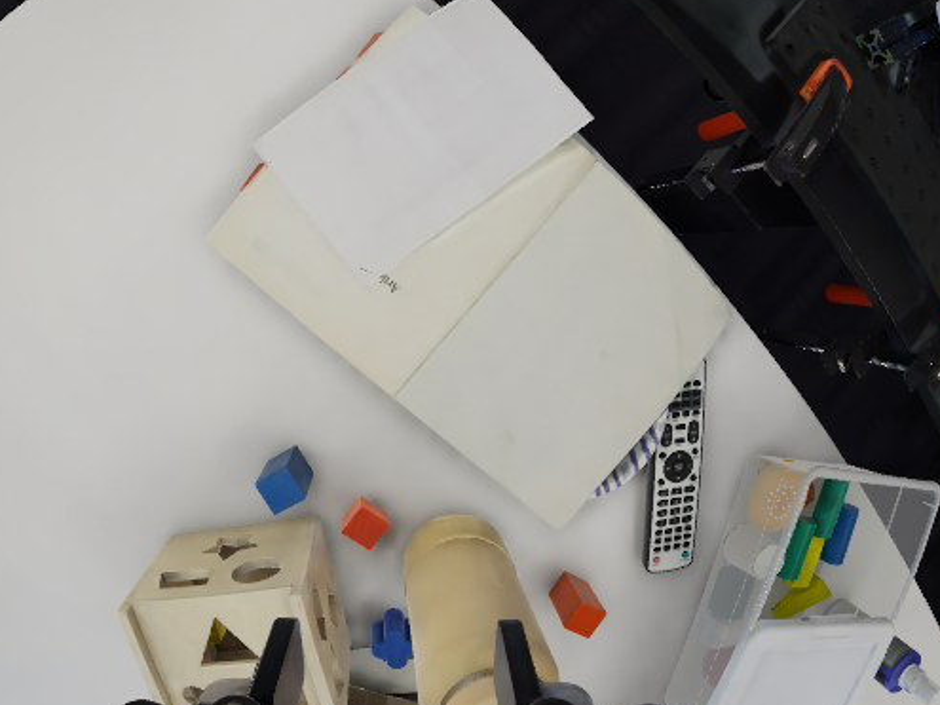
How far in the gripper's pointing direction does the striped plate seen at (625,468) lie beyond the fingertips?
Roughly 32.6 cm ahead of the tips.

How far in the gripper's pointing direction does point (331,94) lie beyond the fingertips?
Roughly 31.1 cm ahead of the tips.

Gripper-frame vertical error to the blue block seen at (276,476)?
Move the gripper 5.8 cm down.

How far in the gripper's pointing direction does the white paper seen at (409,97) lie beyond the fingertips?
Roughly 31.2 cm ahead of the tips.

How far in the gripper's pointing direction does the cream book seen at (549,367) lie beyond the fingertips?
Roughly 31.4 cm ahead of the tips.

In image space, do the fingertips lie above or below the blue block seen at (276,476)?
In the shot, the fingertips are below the blue block seen at (276,476).

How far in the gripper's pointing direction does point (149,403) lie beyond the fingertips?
Roughly 34.1 cm ahead of the tips.

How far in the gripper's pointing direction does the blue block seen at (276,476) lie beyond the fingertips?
Roughly 28.7 cm ahead of the tips.

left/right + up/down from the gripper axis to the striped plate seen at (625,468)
The in-plane displacement from the gripper axis to the striped plate seen at (625,468) amounts to 18.2 cm right and 6.8 cm down.

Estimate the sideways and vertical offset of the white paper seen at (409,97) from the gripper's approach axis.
It's 0.2 cm right and 22.2 cm up in the gripper's frame.

